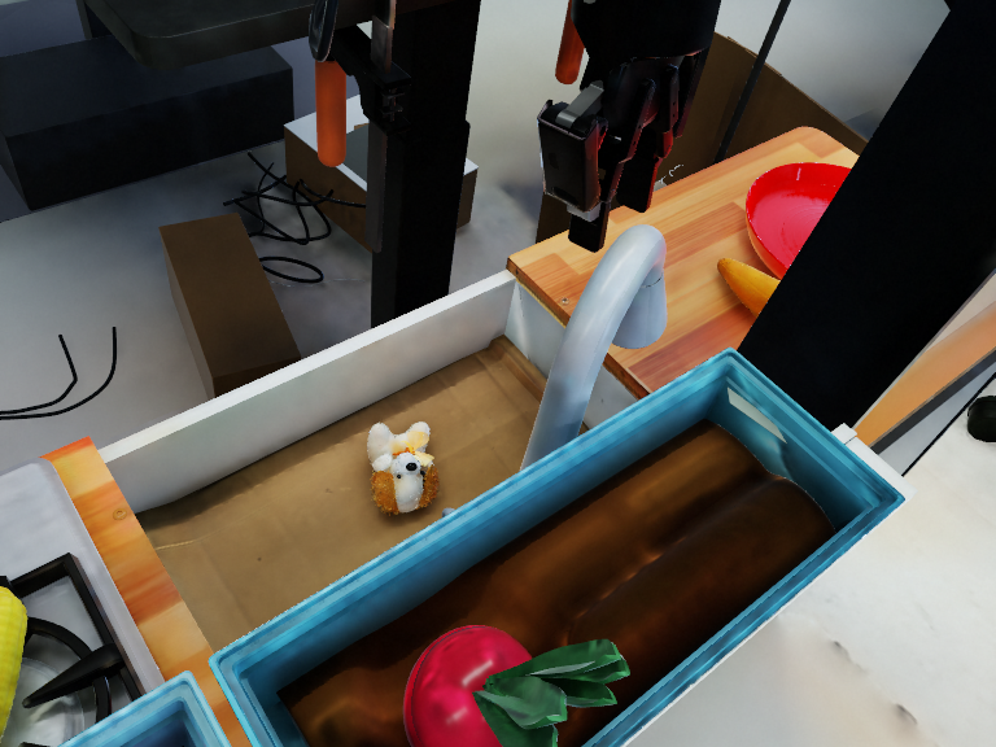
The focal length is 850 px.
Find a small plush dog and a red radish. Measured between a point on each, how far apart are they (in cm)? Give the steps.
Small plush dog: at (396, 463), depth: about 59.8 cm
Red radish: at (480, 693), depth: about 27.1 cm
Difference across the image: about 7.7 cm
Depth difference = 59.8 - 27.1 = 32.7 cm
Total distance = sqrt(difference across the image^2 + depth difference^2) = sqrt(7.7^2 + 32.7^2) = 33.6 cm
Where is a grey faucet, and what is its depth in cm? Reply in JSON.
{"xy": [625, 292], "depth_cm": 34.4}
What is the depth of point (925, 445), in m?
0.81
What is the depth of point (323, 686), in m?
0.30
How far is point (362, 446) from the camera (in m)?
0.63
